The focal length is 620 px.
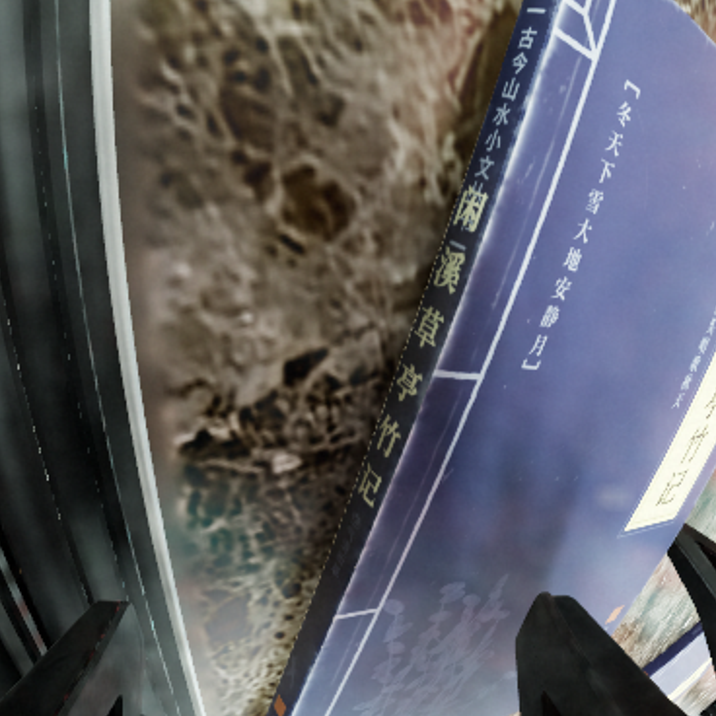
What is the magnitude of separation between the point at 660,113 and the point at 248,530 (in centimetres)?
9.3

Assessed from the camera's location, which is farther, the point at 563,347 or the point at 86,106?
the point at 563,347

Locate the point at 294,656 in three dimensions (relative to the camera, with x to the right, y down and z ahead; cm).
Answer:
(-1.2, 5.7, 10.9)

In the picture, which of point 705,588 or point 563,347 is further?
point 705,588

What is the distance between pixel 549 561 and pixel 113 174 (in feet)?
0.390

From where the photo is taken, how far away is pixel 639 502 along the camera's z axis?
0.475 feet

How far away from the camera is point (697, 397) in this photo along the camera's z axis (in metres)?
0.137

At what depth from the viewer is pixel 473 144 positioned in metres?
0.082

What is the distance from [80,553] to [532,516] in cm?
9.2

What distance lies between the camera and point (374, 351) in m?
0.089

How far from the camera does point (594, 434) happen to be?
0.382 ft

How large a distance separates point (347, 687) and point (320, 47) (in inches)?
4.46

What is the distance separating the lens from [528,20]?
0.241 ft

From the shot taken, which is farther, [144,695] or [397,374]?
[144,695]

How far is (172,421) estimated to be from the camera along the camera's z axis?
0.252 feet

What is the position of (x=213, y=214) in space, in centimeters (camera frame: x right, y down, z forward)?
(-1.6, -1.6, 6.8)

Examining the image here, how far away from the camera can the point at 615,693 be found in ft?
0.222
